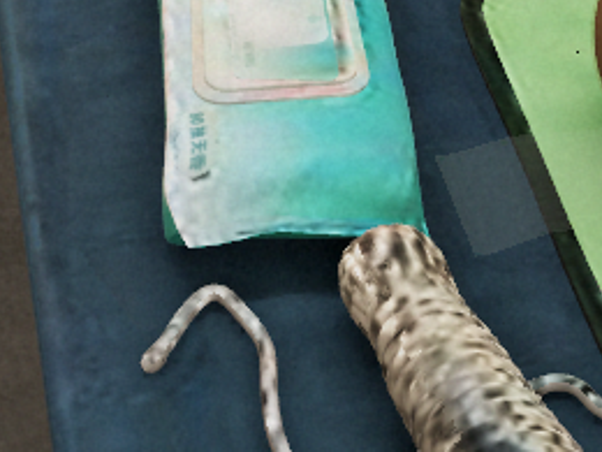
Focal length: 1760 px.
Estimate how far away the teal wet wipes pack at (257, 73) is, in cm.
68.0
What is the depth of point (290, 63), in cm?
66.8
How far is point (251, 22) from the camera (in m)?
0.689
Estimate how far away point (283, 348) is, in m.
0.612
